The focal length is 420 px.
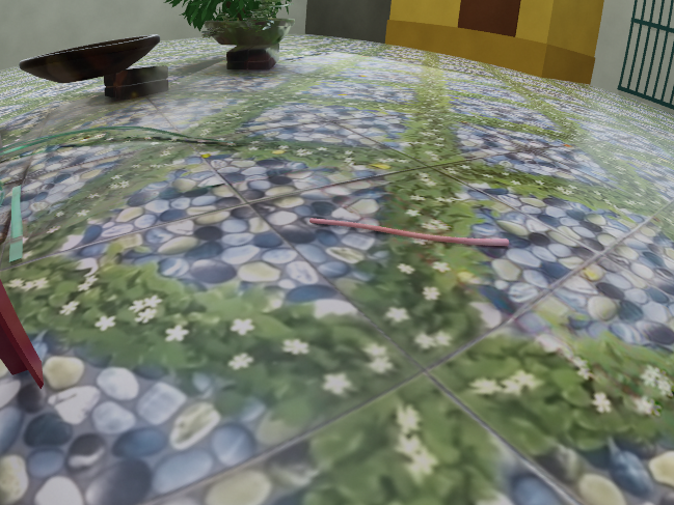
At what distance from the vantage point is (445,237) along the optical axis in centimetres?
52.1

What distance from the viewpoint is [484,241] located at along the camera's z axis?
20.38 inches

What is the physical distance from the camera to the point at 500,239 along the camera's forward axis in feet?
1.71

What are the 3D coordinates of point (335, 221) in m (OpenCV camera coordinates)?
(-0.001, -0.041, 0.544)

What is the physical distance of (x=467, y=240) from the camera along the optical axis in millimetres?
518

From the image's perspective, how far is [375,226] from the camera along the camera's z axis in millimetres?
536

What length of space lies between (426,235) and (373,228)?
69mm

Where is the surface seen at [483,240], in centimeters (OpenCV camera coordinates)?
(19.0, -1.6, 51.8)

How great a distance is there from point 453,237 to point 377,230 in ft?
0.32

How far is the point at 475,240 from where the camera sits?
0.52m

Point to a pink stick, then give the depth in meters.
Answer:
(499, 242), 0.517 meters

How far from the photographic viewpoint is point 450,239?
0.52 meters

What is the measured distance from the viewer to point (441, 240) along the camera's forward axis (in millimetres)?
521
